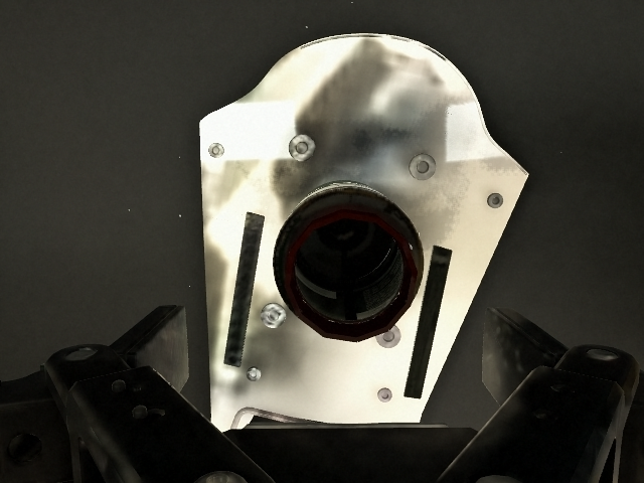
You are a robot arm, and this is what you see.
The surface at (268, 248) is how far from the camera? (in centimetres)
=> about 29.9 cm
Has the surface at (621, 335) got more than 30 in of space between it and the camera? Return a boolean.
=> false
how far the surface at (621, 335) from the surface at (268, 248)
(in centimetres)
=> about 23.2 cm
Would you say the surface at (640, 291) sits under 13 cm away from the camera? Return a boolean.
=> false
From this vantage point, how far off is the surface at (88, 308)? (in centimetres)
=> about 33.1 cm
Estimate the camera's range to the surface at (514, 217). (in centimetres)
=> about 31.6 cm
